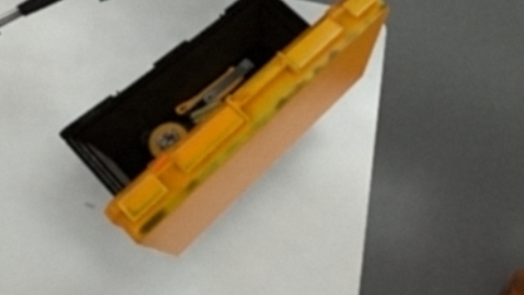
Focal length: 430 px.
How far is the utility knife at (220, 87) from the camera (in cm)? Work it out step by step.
Physical span ≈ 14.6 cm
Opposite edges: (183, 115), (251, 65)
Apparent span = √((251 - 183)² + (115 - 65)²) = 84 px
Depth = focal length × physical span / apparent span = 430 × 14.6 / 84 = 74.7 cm
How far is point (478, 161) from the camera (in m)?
1.56
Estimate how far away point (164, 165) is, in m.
0.37
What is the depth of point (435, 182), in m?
1.51
